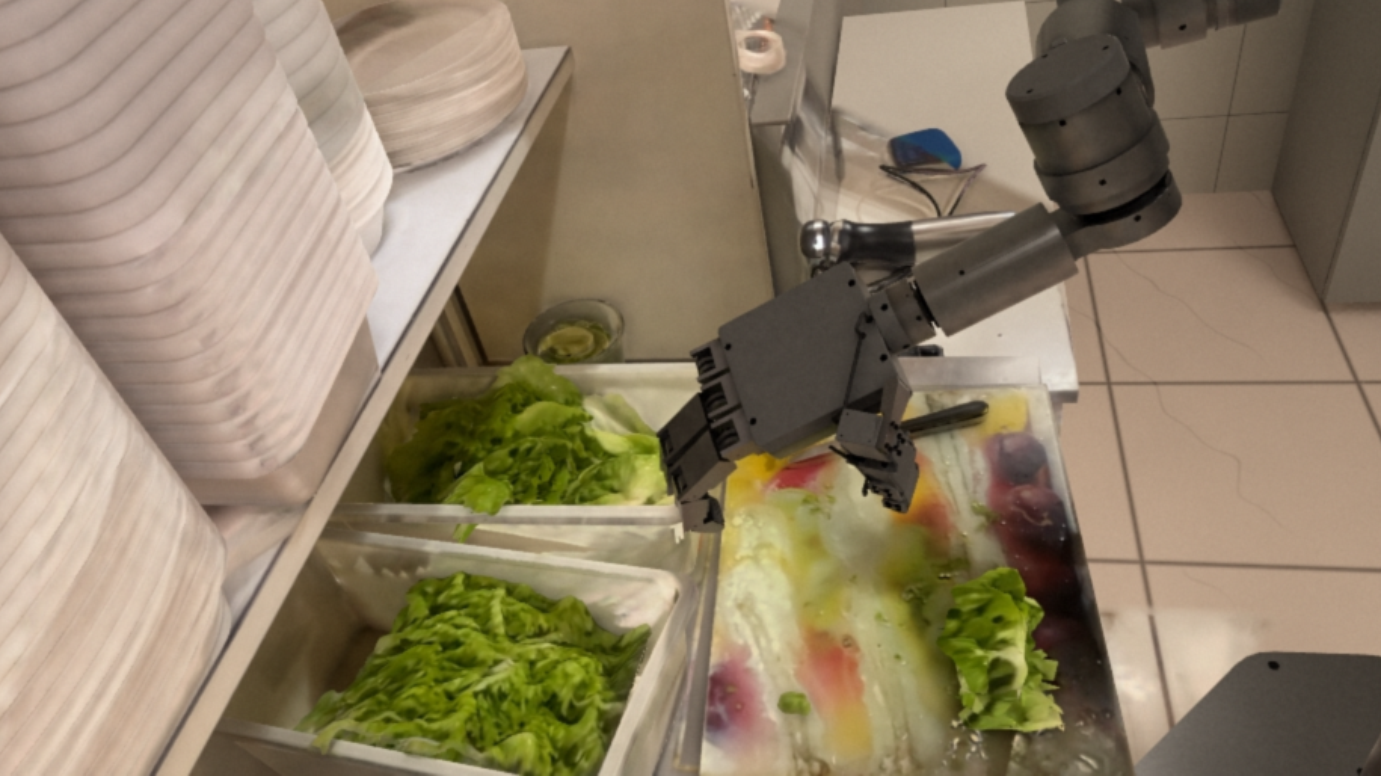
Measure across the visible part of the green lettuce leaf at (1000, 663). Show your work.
Physical span ≈ 10.9 cm
Endpoints: (976, 579), (1019, 730)
Apparent span = √((1019 - 976)² + (730 - 579)²) = 157 px
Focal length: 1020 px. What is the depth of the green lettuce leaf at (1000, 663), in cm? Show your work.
Depth = focal length × physical span / apparent span = 1020 × 10.9 / 157 = 70.8 cm
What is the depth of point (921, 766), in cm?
73.0
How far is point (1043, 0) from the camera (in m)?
2.360
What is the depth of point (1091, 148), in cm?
56.8
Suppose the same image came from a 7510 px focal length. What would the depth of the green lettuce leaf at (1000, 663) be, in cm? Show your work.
Depth = focal length × physical span / apparent span = 7510 × 10.9 / 157 = 521.4 cm
